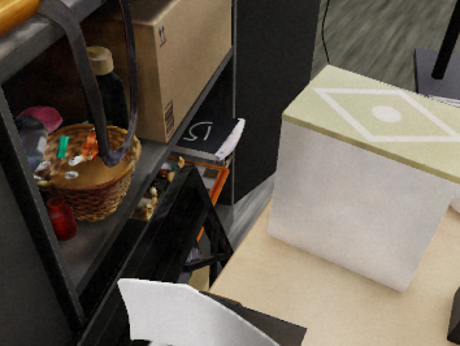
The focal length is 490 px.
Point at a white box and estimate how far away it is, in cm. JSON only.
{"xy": [338, 180], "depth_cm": 43.9}
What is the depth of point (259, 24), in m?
1.44
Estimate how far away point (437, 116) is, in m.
0.44
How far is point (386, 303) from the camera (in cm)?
47.8
